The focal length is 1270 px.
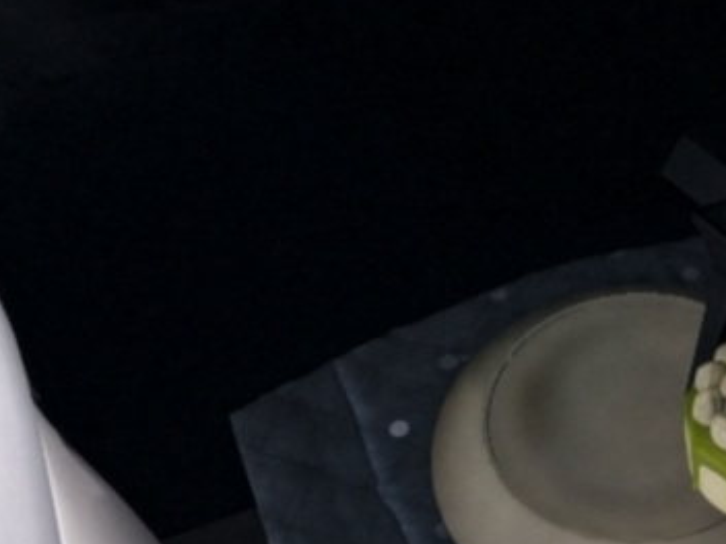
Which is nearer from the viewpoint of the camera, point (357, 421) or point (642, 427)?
point (642, 427)

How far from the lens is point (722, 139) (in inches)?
19.78

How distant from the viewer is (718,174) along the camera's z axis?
494 mm

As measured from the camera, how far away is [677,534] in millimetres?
524

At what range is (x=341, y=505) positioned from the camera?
0.606 meters

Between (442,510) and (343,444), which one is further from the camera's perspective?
(343,444)

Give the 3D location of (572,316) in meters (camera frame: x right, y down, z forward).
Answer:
(0.103, 0.022, 0.622)

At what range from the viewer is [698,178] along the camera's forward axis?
0.501 m

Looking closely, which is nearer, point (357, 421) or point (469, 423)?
point (469, 423)

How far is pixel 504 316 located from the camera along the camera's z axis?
0.665 metres

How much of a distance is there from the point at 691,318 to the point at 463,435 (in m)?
0.125

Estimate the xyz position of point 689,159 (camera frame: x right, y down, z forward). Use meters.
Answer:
(0.132, -0.045, 0.505)

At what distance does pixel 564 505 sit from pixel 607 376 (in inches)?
2.90

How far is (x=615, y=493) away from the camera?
0.547 metres

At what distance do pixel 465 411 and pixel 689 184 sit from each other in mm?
166

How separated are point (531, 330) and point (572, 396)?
0.045m

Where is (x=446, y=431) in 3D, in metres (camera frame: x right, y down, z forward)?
(0.040, 0.077, 0.610)

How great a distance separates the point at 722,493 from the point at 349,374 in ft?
0.750

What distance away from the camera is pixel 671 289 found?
2.066 feet

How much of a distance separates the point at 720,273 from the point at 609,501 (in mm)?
114

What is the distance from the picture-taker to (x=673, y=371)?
23.01 inches
